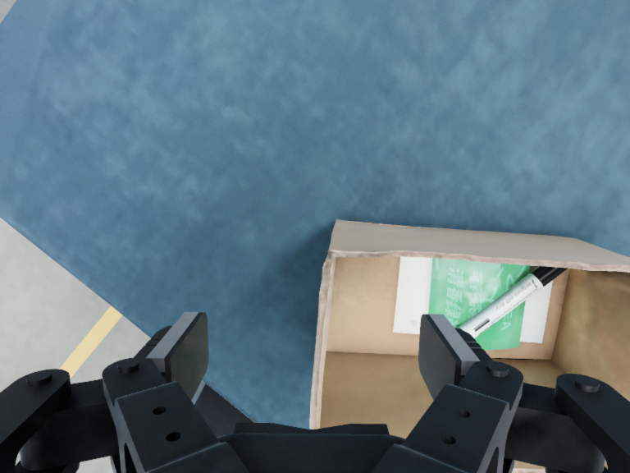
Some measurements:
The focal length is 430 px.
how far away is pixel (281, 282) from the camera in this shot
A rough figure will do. About 0.41 m.
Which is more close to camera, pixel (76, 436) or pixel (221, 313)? Pixel (76, 436).
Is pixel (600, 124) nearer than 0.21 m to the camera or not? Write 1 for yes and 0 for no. 0
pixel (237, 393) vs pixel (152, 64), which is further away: Pixel (237, 393).
